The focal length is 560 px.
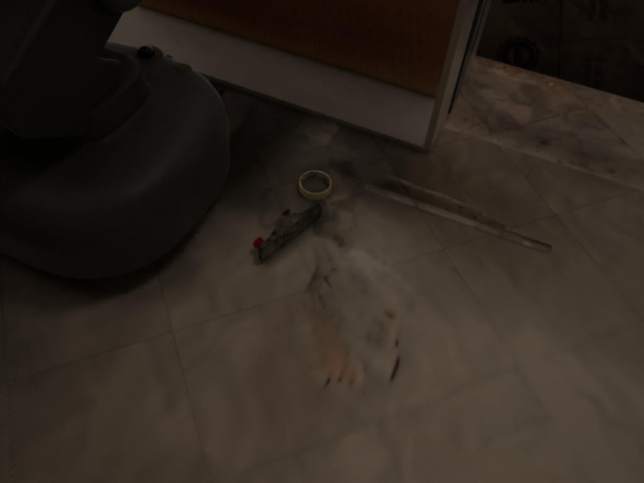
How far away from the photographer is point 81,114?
1.04 meters

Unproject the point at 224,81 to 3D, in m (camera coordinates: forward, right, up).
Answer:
(1.663, -0.291, 0.479)

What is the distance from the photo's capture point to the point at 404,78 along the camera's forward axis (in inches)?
64.81

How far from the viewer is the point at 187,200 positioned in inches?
45.98

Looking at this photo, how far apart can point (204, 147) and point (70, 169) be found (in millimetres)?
266

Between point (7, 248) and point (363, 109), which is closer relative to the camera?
point (7, 248)

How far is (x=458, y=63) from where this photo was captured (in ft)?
4.62

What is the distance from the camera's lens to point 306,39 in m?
1.70

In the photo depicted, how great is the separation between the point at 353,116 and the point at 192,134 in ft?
1.89

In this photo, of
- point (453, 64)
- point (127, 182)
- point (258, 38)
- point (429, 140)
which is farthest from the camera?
point (258, 38)

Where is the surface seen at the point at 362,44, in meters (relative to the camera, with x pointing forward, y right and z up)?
(1.623, 0.118, 0.574)

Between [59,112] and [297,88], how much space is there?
2.630ft

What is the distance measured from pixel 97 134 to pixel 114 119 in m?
0.05

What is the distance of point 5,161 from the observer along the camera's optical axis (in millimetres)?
1073

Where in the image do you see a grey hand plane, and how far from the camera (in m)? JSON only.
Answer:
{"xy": [288, 226], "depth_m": 1.283}

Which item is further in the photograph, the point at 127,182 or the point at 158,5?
the point at 158,5

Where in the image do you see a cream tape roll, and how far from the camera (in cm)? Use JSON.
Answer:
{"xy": [323, 177], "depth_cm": 144.6}

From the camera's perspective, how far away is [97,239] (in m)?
1.05

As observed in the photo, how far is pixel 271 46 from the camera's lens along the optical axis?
177.3 centimetres
